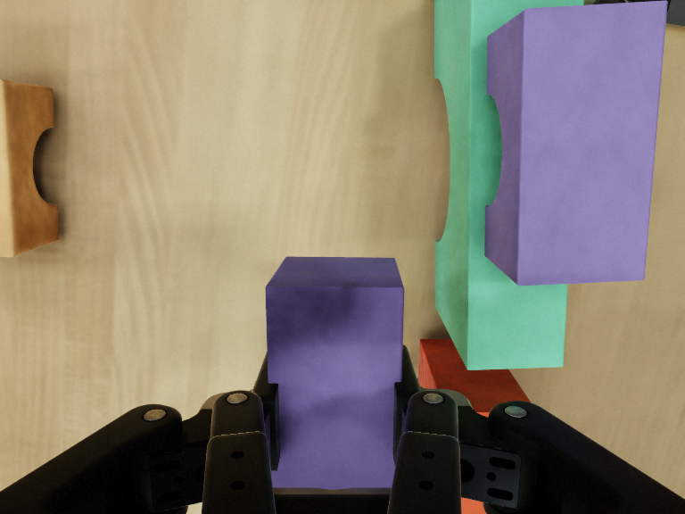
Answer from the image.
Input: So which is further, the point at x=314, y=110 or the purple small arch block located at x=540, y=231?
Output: the point at x=314, y=110
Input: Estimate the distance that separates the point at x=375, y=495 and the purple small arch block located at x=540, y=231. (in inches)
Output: about 3.4 inches
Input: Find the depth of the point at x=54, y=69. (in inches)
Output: about 9.7 inches
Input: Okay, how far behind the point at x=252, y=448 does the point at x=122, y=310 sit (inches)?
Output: about 6.8 inches
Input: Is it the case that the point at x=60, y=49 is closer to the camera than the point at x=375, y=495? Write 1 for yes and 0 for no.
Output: 0
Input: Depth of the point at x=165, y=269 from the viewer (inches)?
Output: about 10.5 inches
